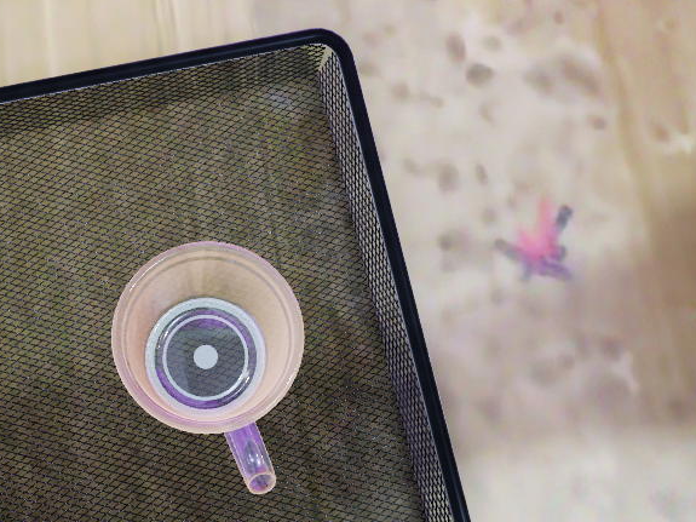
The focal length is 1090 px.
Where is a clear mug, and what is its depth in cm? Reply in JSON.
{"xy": [207, 308], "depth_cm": 49.2}
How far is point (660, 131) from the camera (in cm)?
53.5
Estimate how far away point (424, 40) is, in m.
0.537
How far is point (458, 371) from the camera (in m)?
0.506
